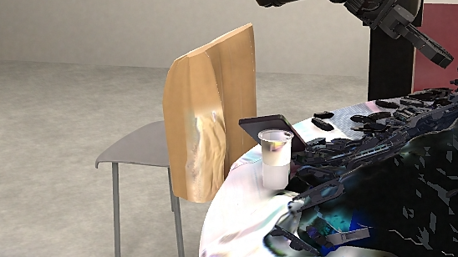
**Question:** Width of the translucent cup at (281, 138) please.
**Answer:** The real-world width of the translucent cup at (281, 138) is close to 0.04 metres.

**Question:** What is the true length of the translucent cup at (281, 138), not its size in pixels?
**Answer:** The physical length of the translucent cup at (281, 138) comes to roughly 0.10 metres.

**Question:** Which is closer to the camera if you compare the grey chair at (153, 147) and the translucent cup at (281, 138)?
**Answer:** Comparing the grey chair at (153, 147) and the translucent cup at (281, 138), the smaller distance from the camera belongs to the translucent cup.

